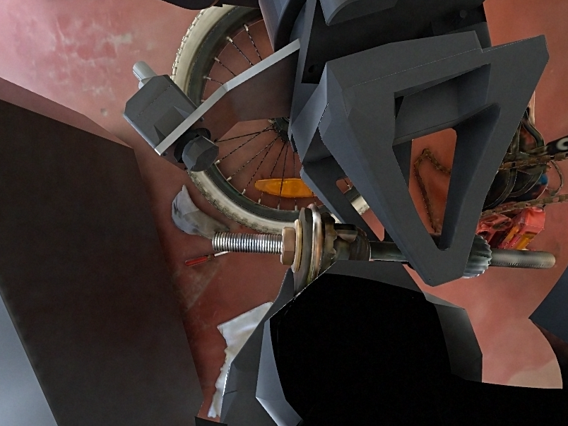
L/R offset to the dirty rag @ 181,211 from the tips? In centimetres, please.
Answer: left by 18.4 centimetres
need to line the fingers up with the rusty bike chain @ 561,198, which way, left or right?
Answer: right
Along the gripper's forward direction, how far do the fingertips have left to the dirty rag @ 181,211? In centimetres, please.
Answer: 21.9 centimetres
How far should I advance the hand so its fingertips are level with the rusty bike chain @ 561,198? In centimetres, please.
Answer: 13.1 centimetres
